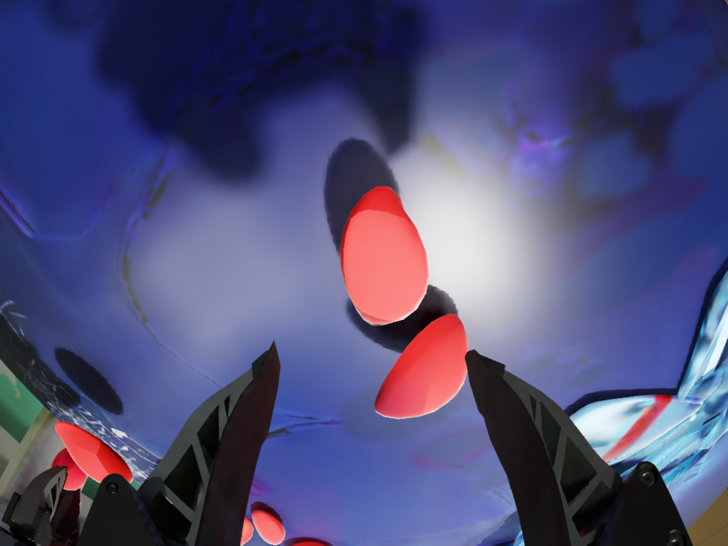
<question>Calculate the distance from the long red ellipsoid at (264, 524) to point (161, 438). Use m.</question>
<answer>about 0.174 metres</answer>
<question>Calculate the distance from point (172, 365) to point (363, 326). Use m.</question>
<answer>about 0.155 metres</answer>
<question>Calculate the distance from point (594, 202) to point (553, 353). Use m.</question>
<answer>about 0.119 metres</answer>
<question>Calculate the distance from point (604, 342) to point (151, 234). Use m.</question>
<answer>about 0.332 metres</answer>
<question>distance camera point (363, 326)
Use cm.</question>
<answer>about 22.8 centimetres</answer>
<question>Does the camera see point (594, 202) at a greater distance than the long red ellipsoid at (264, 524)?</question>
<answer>no</answer>
